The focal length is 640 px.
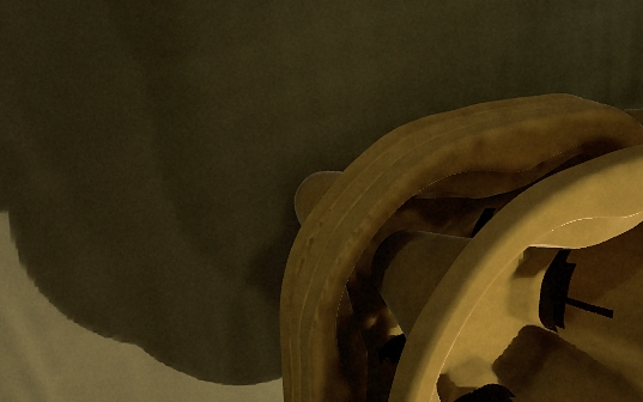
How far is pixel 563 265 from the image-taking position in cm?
16.2

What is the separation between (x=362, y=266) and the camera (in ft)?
0.582

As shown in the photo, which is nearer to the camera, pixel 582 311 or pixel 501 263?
pixel 501 263

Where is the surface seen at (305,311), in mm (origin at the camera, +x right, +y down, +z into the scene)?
(-3, 21, 119)

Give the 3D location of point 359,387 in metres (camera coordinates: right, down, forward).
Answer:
(0.008, 0.040, 0.136)

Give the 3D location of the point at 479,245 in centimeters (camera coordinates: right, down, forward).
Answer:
(2.3, 0.7, 9.2)

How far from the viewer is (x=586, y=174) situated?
3.88 inches

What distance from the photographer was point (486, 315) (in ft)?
0.542

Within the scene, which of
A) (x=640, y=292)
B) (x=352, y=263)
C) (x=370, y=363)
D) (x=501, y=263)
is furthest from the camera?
(x=370, y=363)

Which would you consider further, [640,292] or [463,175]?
[640,292]

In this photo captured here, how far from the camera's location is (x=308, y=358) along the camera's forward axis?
4.79 inches

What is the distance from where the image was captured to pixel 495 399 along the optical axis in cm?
16.6

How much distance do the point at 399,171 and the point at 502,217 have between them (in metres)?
0.026

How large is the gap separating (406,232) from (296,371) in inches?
1.43

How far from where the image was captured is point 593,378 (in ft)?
0.565

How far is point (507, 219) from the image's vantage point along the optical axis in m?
0.093

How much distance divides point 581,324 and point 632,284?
19mm

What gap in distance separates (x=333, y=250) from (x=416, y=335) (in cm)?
2.8

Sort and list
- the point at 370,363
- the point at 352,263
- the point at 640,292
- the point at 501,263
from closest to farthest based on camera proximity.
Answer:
the point at 501,263 → the point at 352,263 → the point at 640,292 → the point at 370,363

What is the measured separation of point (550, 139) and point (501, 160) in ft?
0.045

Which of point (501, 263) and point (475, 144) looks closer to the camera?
point (501, 263)

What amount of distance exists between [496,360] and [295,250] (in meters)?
0.081

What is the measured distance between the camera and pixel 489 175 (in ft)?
0.436
